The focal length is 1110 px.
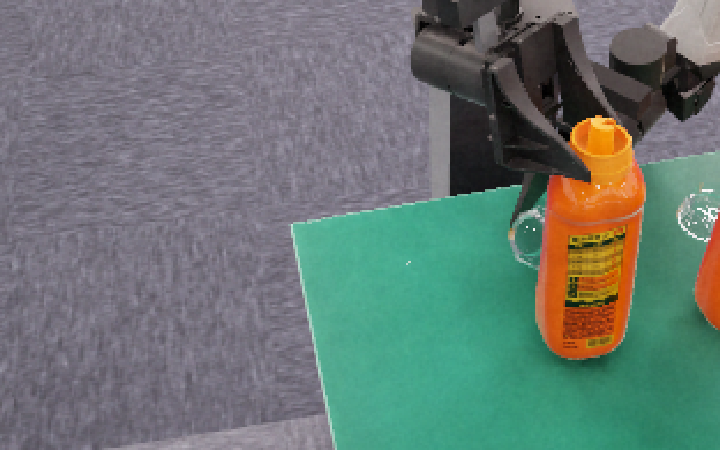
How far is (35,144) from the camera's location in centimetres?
248.0

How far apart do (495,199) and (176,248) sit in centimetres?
112.3

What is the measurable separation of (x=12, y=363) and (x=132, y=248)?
1.095 feet

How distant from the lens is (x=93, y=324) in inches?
83.27

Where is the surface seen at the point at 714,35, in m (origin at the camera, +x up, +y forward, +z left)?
(0.201, 1.171, -0.377)

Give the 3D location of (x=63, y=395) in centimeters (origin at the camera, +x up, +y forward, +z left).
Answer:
(-30.7, 200.4, 53.3)

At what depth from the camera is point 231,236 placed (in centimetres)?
225.3

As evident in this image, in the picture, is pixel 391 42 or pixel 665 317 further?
pixel 391 42

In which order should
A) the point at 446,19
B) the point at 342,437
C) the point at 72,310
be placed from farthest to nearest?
the point at 72,310 > the point at 342,437 > the point at 446,19

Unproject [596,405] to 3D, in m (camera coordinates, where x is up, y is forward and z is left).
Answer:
(-0.172, 1.051, -0.227)

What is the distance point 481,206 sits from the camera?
4.073 feet

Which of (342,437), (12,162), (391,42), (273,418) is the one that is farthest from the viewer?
(391,42)

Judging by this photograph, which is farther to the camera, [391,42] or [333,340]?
[391,42]

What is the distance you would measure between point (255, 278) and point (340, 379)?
43.34 inches

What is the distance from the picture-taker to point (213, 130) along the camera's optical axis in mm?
2480

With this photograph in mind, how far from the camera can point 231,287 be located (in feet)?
7.08

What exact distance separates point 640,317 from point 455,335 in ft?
0.62

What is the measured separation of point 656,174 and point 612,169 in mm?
381

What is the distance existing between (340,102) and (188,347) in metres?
0.73

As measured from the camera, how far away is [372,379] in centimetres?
108.6

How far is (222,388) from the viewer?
1994 millimetres

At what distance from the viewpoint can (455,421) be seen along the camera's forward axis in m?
1.05

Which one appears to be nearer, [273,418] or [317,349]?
[317,349]
